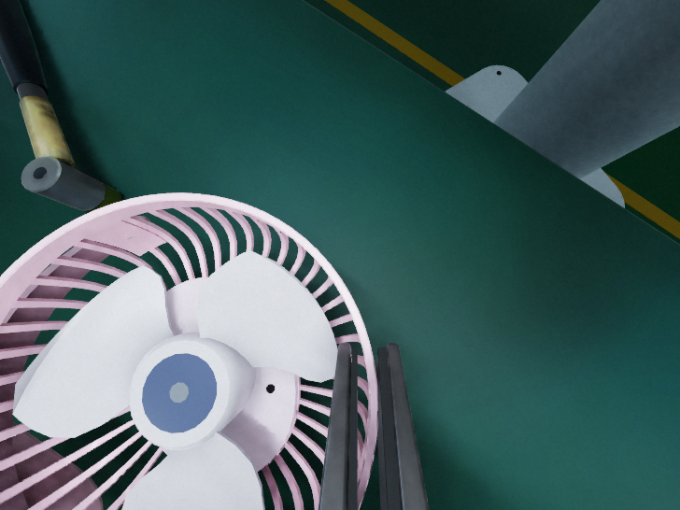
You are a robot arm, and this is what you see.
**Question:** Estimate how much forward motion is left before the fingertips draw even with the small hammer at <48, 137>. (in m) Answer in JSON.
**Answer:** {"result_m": 0.13}

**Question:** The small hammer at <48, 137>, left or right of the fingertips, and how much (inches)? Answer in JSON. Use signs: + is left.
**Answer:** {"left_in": 8}

